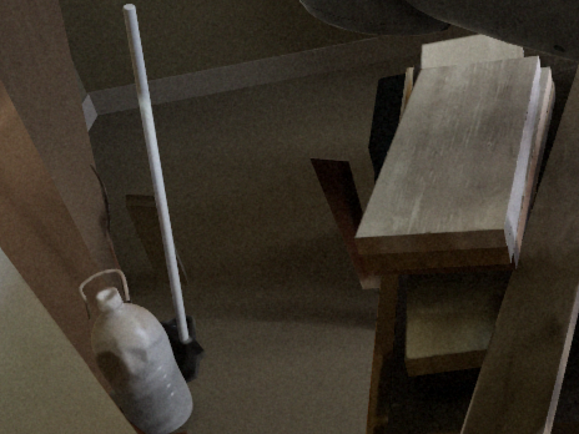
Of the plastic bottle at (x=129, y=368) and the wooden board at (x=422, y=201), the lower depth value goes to the wooden board.
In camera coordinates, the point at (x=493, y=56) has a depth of 124 cm.
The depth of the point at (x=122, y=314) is 213 cm.
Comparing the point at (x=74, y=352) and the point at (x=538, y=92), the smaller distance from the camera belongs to the point at (x=538, y=92).
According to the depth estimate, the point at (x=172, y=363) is 221 cm from the camera.
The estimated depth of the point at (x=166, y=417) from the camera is 221 cm.
